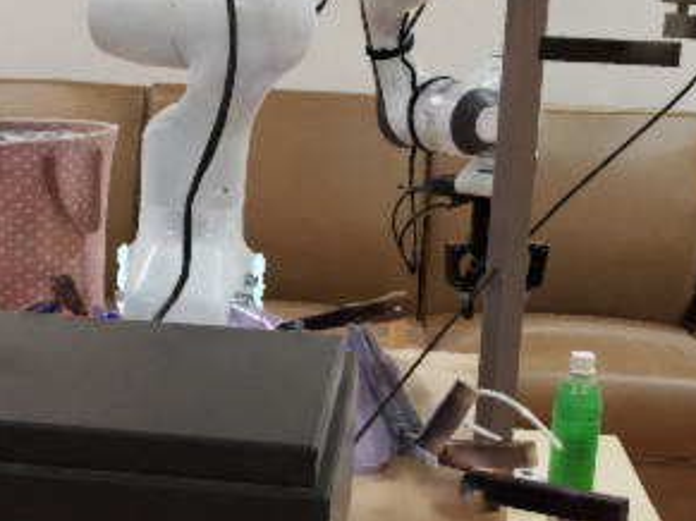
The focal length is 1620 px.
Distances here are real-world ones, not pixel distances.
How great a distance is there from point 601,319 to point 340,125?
65.9 cm

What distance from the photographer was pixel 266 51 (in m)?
1.601

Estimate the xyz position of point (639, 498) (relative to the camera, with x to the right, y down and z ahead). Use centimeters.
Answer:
(39.9, 32.8, 227.3)

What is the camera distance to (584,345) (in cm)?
295.5

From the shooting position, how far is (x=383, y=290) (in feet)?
11.026

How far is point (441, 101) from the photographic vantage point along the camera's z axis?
2099 millimetres

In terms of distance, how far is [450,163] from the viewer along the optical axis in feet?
11.081

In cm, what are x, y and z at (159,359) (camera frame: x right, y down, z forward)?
(-13.7, 7.2, 117.2)

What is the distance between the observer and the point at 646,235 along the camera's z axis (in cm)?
335.3

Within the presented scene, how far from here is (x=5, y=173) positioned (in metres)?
1.991

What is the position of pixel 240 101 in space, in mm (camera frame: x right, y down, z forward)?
(-109, -161, 1639)

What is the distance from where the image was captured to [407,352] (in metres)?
1.855

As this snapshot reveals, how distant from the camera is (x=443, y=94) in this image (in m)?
2.104
